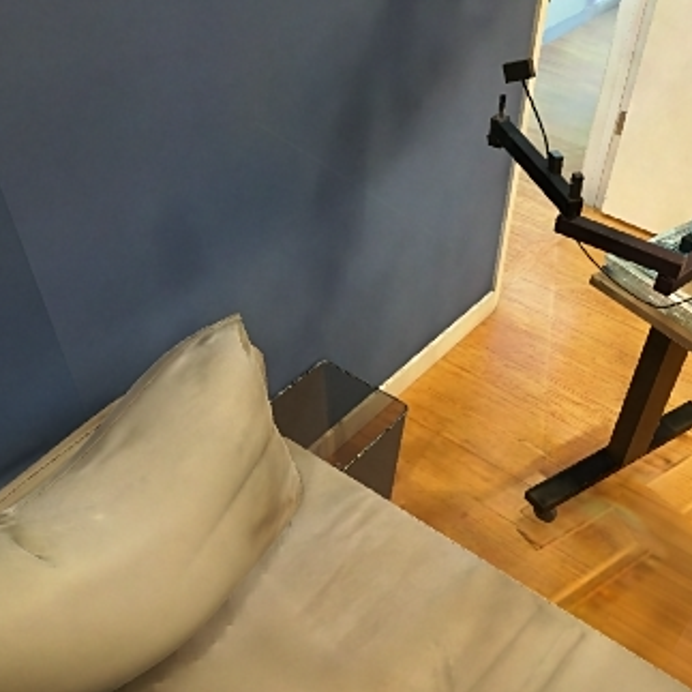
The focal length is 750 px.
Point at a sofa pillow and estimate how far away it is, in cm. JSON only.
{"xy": [174, 534], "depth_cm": 105.1}
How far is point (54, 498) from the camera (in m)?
1.042
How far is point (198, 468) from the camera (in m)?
1.080
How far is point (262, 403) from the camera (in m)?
1.166
